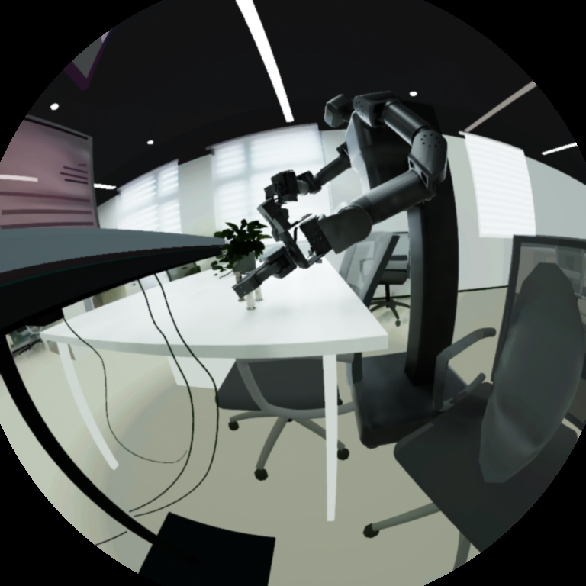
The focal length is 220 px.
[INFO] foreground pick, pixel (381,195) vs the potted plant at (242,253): pixel (381,195)
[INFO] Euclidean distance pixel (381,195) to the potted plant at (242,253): 107.1 centimetres
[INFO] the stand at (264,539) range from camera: 38.9 centimetres
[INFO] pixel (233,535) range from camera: 39.8 centimetres
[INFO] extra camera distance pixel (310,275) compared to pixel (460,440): 65.6 centimetres
